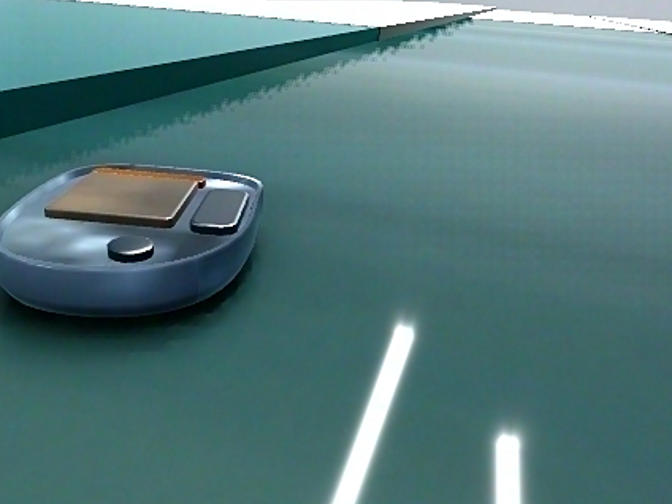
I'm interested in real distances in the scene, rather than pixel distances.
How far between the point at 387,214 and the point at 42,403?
0.247 ft

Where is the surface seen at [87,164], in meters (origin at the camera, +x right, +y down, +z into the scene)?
(-0.056, -0.020, 0.130)

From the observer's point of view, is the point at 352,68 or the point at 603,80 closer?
the point at 352,68

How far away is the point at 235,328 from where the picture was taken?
74 millimetres

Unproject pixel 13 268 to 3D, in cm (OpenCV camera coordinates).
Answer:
(-3.7, 0.2, 6.6)

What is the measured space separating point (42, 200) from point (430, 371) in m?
0.061

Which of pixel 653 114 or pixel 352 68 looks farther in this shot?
pixel 352 68

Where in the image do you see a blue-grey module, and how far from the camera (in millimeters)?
(156, 216), 81 millimeters

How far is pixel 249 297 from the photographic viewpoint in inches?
3.21

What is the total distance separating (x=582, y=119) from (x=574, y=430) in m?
0.199

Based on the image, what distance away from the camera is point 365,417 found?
6.1cm

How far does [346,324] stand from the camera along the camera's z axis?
78 mm

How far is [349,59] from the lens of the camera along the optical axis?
375 millimetres

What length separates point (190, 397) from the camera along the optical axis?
0.200ft

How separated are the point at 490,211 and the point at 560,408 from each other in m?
0.064

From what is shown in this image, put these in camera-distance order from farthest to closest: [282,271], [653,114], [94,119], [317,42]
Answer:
1. [317,42]
2. [653,114]
3. [94,119]
4. [282,271]

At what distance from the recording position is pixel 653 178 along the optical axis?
0.162 metres

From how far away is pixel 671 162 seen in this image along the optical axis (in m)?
0.181
